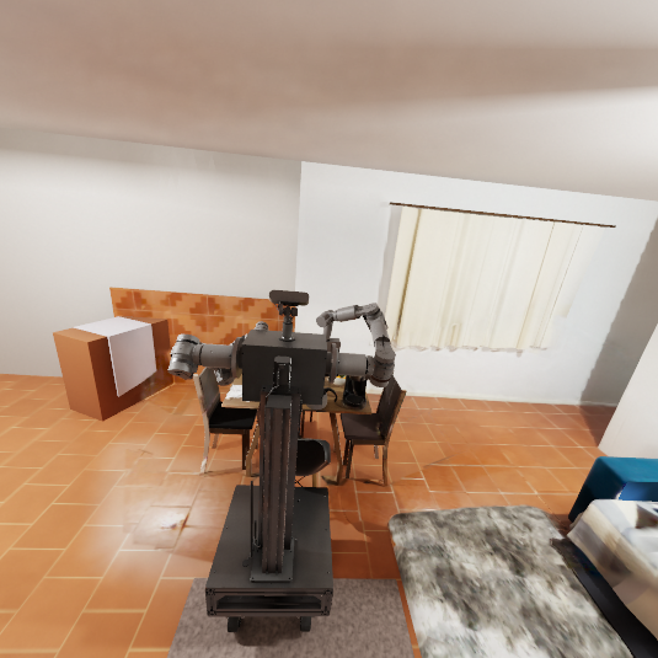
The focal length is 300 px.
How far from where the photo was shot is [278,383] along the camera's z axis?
41.30 inches

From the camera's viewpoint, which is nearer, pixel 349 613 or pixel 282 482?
pixel 282 482

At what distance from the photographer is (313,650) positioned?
1323mm

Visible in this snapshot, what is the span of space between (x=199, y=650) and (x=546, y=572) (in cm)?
189.4

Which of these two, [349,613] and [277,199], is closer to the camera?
[349,613]

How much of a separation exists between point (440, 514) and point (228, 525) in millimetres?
1436

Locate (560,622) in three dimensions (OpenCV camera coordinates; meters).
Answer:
(1.174, 1.496, 1.496)

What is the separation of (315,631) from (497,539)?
1260mm

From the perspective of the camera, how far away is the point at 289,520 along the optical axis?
124.8cm

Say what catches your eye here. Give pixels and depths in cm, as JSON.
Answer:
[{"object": "grey shaggy rug", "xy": [543, 619], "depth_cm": 150.1}, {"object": "chair", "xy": [373, 424], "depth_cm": 224.4}]

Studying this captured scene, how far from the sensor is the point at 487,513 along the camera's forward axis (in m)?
2.091

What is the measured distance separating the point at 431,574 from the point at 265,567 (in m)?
1.028

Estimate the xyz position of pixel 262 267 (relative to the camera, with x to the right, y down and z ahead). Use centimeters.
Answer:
(-67.1, -61.4, 307.9)

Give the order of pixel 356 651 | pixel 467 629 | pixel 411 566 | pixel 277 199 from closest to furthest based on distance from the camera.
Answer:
1. pixel 356 651
2. pixel 467 629
3. pixel 411 566
4. pixel 277 199

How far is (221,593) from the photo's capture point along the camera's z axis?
1.188 m

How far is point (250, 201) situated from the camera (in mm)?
2886

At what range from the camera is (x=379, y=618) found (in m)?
1.460

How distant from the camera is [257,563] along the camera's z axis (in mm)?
1260
